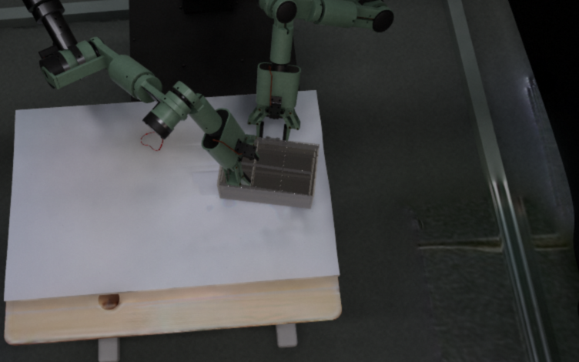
Operator: Say the depth of the spot at pixel (271,101).
Robot: about 1.49 metres
Operator: How far away does the spot at pixel (361,25) sit from the point where this was shot?
Robot: about 1.55 metres
Operator: Tell me the distance from the viewpoint to the spot at pixel (410,129).
Robot: about 2.37 metres
Operator: Does the gap between the lens and the spot at pixel (333,187) exceed 1.4 metres? Reply YES or NO.
Robot: YES
Operator: Could you tell me how far apart the spot at pixel (543,309) and the spot at pixel (575,244) really are?
Robot: about 0.24 metres
